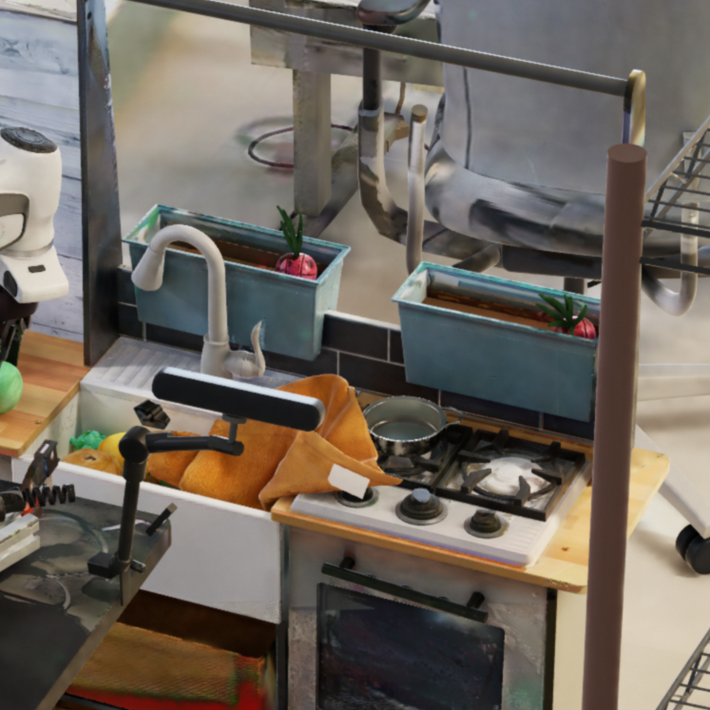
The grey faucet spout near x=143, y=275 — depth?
4.48m
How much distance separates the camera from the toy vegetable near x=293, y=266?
4.47m
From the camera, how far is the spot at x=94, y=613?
3.92m
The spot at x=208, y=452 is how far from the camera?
4.44m
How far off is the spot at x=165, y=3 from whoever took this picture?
4.32m
